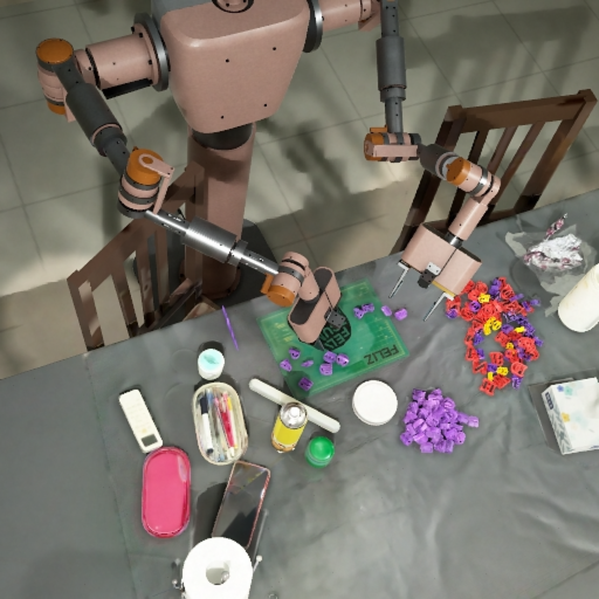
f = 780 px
The scene depth at the white round lid @ (371, 404) is 1.75m.
Of the pink-edged smartphone @ (232, 520) and the spot at pixel (543, 116), the one sitting further away is the spot at pixel (543, 116).
The spot at pixel (426, 544) appears at a camera distance of 1.64m.
The distance between the camera and the pink oval lid @ (167, 511) comes out to 1.60m.
The distance from the white round lid @ (371, 404) to the spot at pixel (392, 111) is 0.67m.
